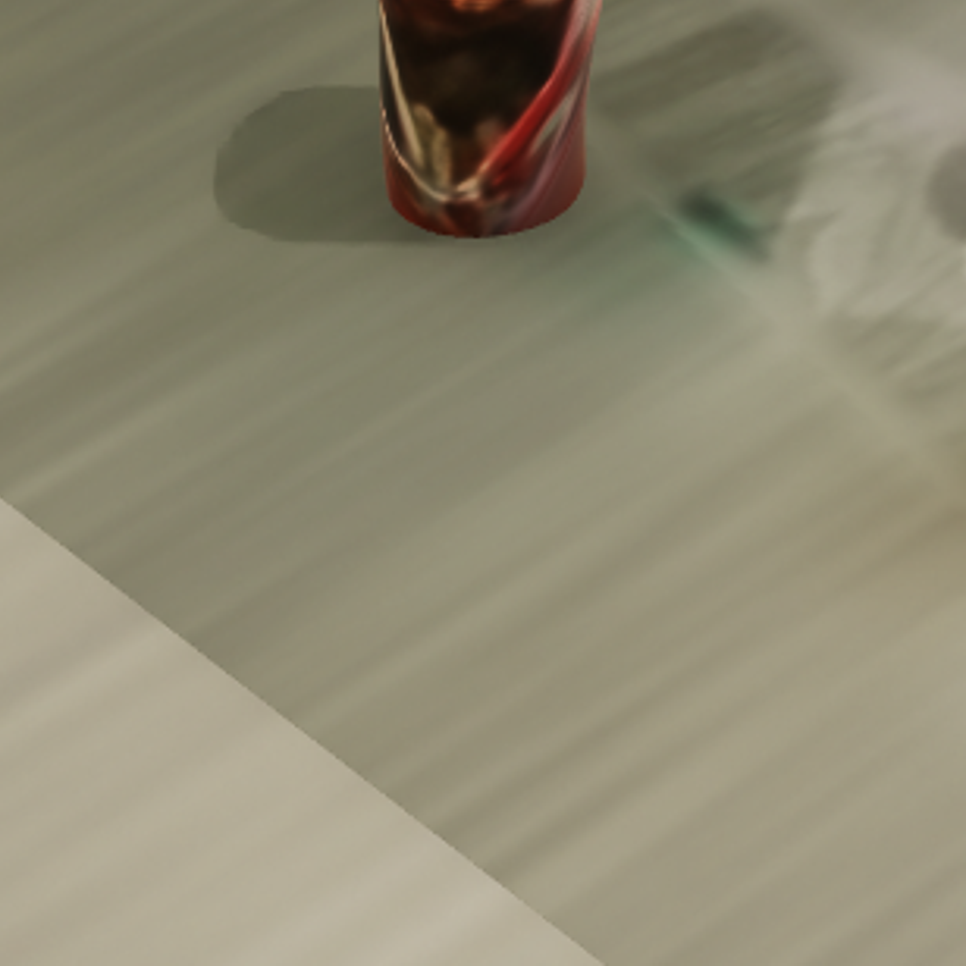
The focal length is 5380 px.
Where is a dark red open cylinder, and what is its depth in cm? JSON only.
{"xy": [493, 39], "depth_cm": 143.4}
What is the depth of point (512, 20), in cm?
143.0
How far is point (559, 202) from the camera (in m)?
1.490
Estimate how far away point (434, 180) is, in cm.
147.2
